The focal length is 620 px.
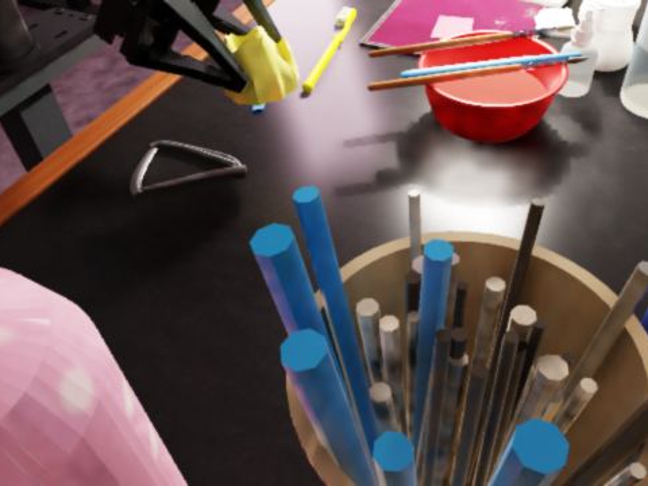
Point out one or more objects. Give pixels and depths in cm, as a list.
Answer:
- blue rod [300,359]: 13.3 cm
- brown handled brush [432,45]: 49.4 cm

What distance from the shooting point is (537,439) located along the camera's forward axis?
0.11m

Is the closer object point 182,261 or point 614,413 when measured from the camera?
point 614,413

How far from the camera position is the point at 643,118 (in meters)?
0.49

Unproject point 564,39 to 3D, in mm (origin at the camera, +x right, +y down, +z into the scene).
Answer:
(232, -195, 587)

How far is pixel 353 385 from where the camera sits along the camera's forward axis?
8.86 inches

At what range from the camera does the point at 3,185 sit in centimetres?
176.5

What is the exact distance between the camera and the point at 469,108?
1.478 ft

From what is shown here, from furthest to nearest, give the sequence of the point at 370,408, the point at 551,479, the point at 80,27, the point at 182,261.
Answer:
1. the point at 80,27
2. the point at 182,261
3. the point at 370,408
4. the point at 551,479

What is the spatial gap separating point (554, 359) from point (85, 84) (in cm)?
221.7

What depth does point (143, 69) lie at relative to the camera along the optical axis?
2.16 m

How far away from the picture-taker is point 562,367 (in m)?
0.15

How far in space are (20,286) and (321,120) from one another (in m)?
0.41

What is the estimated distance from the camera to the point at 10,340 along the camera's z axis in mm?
121

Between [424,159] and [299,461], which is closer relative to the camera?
[299,461]

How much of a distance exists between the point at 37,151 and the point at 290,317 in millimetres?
558

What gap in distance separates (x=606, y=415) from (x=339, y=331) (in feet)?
0.30

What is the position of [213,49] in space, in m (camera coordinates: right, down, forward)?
(-0.073, -0.129, 0.413)
